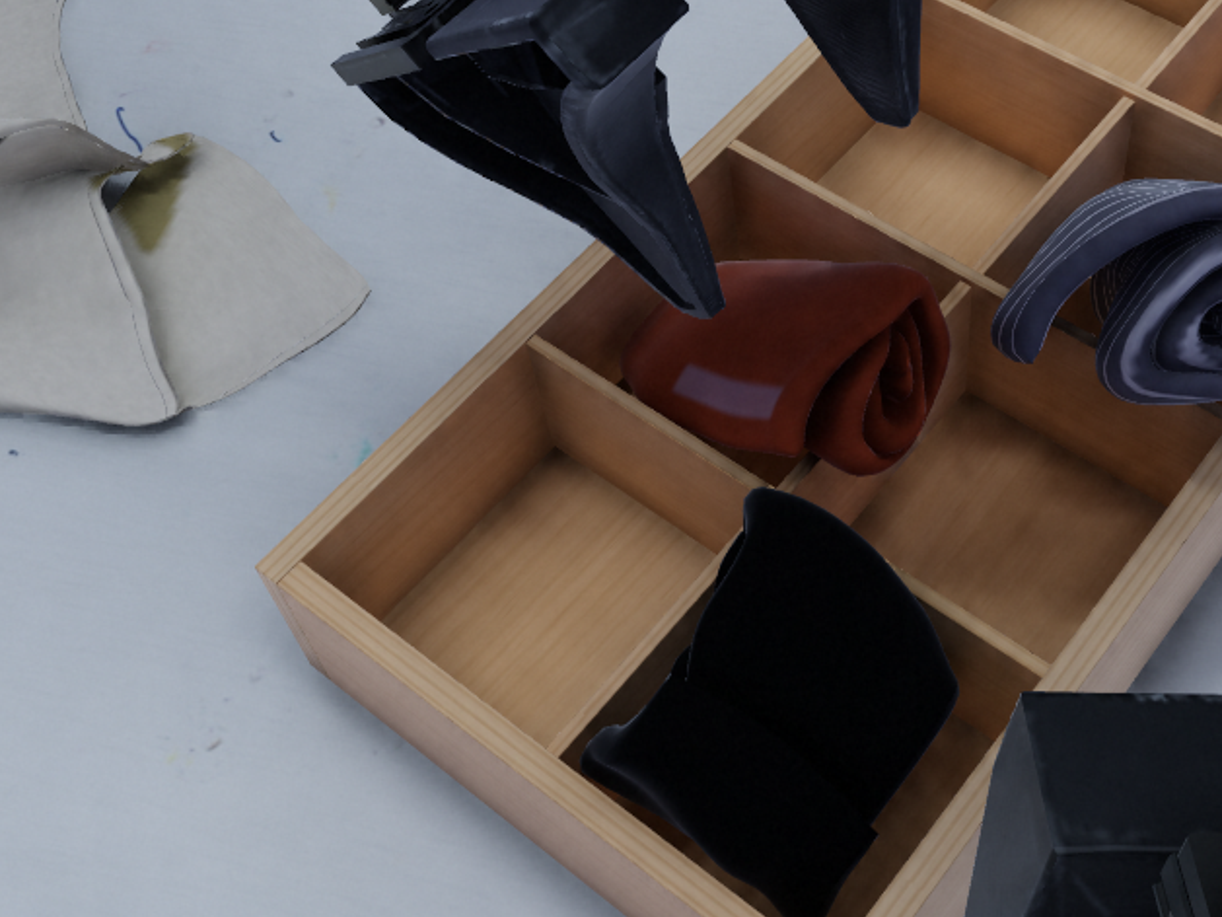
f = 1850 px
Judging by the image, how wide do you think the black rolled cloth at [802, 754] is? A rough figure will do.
Probably around 0.05 meters.
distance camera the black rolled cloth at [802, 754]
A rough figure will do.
0.35 meters, roughly.
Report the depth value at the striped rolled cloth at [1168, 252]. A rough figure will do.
I'd say 0.40 meters.
